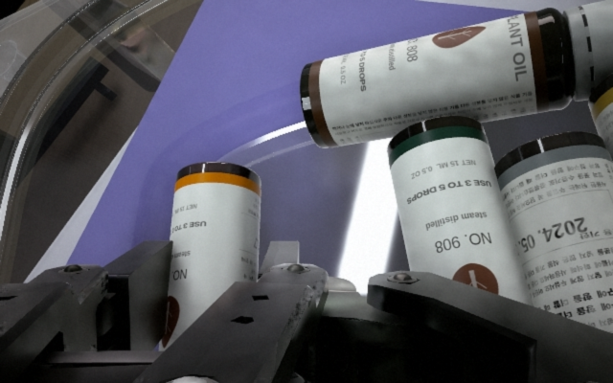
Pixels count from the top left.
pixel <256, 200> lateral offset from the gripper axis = right by 8 mm
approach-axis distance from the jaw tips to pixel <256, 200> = 6 mm
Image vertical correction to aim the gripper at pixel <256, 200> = up
